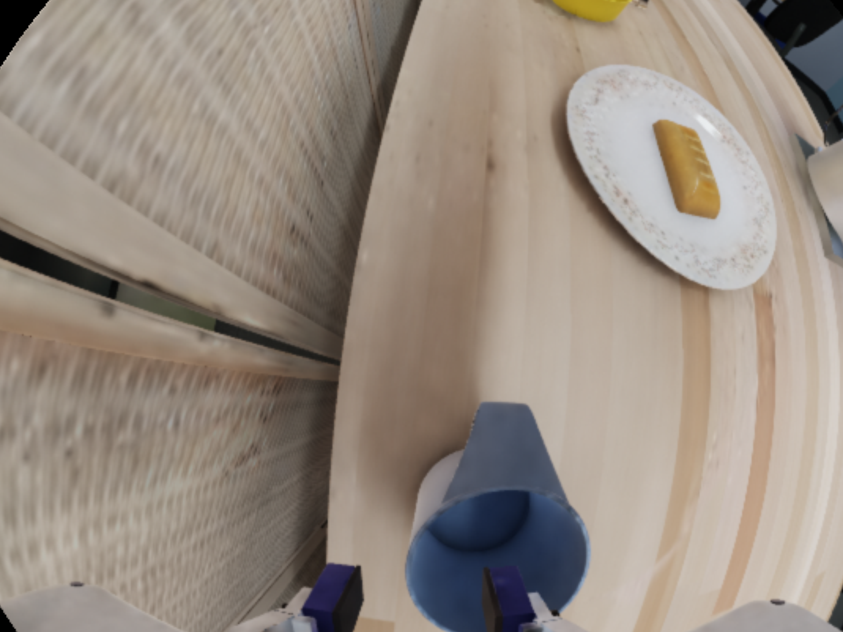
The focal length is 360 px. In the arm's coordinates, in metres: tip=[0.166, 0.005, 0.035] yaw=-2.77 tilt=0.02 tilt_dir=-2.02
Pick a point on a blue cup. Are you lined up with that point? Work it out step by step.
Blue cup: at (484, 522)
Spot straight below the gripper: (427, 504)
Error right in the image ~ 0.038 m
Error up in the image ~ -0.014 m
Image right, in the arm's axes = (cos(yaw), sin(yaw)) = (cos(-2.77), sin(-2.77)) = (-0.932, -0.363)
Image up, in the arm's axes = (-sin(yaw), cos(yaw)) = (0.363, -0.932)
Move = error right * image right + error up * image up = 0.038 * (-0.932, -0.363) + (-0.014) * (0.363, -0.932) = (-0.040, -0.001) m
Goal = tip + move = (0.166, 0.005) + (-0.040, -0.001) = (0.126, 0.004) m
Distance to move = sqrt((-0.040)**2 + (-0.001)**2) = 0.040 m
Lined up (within 0.02 m)? 0.040 >= 0.02, so no
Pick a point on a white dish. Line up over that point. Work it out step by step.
White dish: at (684, 243)
Spot straight below the gripper: (427, 504)
Error right in the image ~ 0.209 m
Error up in the image ~ 0.190 m
Image right, in the arm's axes = (cos(yaw), sin(yaw)) = (cos(-2.77), sin(-2.77)) = (-0.932, -0.363)
Image up, in the arm's axes = (-sin(yaw), cos(yaw)) = (0.363, -0.932)
Move = error right * image right + error up * image up = 0.209 * (-0.932, -0.363) + 0.190 * (0.363, -0.932) = (-0.126, -0.253) m
Goal = tip + move = (0.166, 0.005) + (-0.126, -0.253) = (0.040, -0.248) m
Distance to move = sqrt((-0.126)**2 + (-0.253)**2) = 0.283 m
Lined up to begin with (within 0.02 m)? 0.283 >= 0.02, so no
